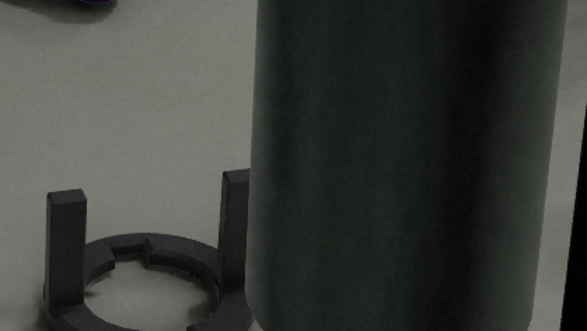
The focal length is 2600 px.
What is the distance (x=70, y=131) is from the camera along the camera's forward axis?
0.690 metres

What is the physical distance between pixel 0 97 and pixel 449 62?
0.453m

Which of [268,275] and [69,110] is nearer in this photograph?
[268,275]

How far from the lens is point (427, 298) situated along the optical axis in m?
0.273

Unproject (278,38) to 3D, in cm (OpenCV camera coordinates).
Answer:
(-0.2, -1.3, 26.6)

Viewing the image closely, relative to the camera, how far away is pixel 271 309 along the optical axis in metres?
0.282

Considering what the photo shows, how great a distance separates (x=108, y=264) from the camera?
63.1cm

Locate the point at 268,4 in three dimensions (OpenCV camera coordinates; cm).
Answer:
(-0.3, -1.6, 26.7)

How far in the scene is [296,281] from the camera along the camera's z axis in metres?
0.276

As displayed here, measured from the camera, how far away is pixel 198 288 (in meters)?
0.631

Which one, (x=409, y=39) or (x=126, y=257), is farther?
(x=126, y=257)

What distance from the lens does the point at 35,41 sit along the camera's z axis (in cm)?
73.0

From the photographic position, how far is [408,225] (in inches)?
10.55

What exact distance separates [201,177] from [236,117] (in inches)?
1.29

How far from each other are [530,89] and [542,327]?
1.202ft

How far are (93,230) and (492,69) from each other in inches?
15.59

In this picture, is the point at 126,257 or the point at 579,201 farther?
the point at 126,257
